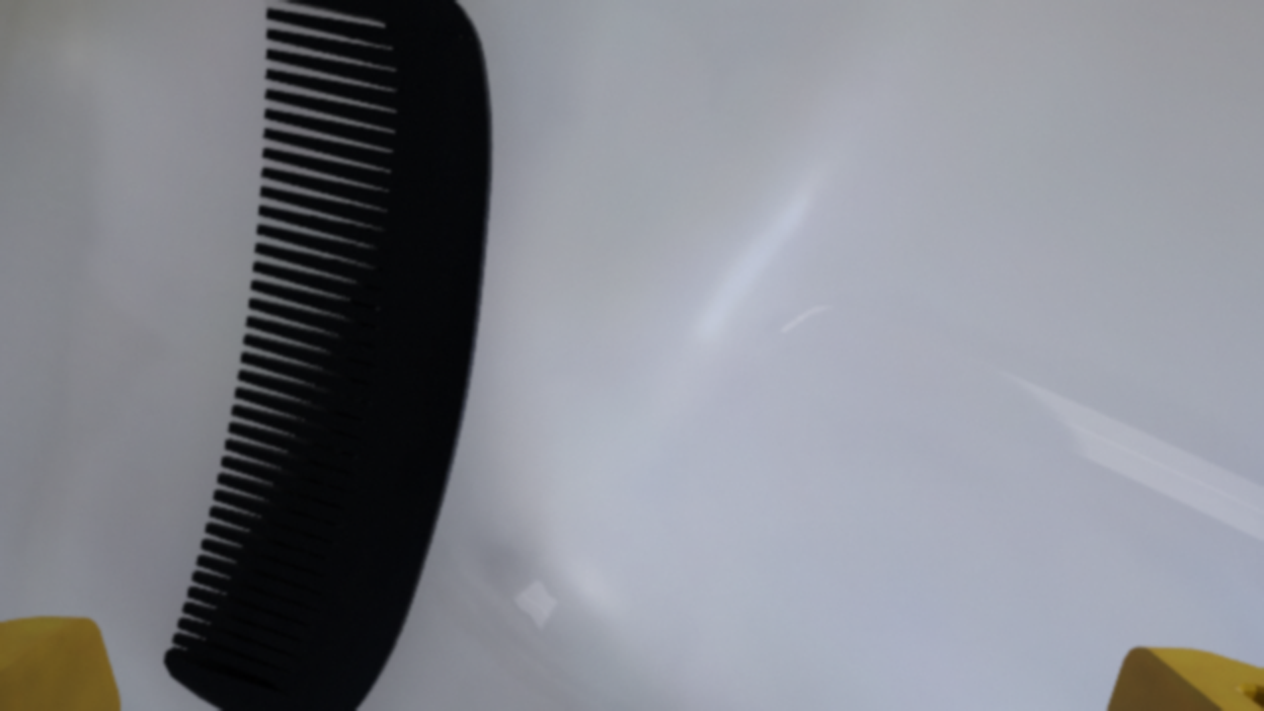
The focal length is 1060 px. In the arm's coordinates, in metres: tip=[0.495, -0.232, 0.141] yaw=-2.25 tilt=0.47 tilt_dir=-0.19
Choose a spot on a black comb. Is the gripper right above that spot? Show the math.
Black comb: at (346, 484)
Going straight down, the gripper lands at: (760, 430)
Offset right in the picture ≈ -0.054 m
Offset up in the picture ≈ 0.000 m
Picture right, in the arm's axes = (cos(yaw), sin(yaw)) = (cos(-2.25), sin(-2.25)) = (-0.628, -0.778)
Picture up, in the arm's axes = (-sin(yaw), cos(yaw)) = (0.778, -0.628)
Move = offset right × picture right + offset up × picture up = -0.054 × (-0.628, -0.778) + 0.000 × (0.778, -0.628) = (0.034, 0.042) m
New position = tip + move = (0.495, -0.232) + (0.034, 0.042) = (0.529, -0.190) m
Distance to move = √(0.034² + 0.042²) = 0.054 m
Lined up (within 0.02 m)? 0.054 ≥ 0.02, so no
